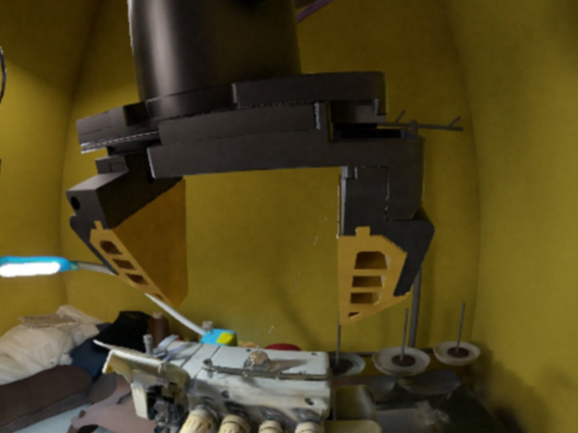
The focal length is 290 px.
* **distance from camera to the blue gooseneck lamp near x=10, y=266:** 153 mm
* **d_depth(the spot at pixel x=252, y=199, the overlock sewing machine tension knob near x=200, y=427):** 429 mm
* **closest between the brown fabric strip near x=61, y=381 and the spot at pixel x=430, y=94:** the brown fabric strip near x=61, y=381
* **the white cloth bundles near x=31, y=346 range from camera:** 371 mm
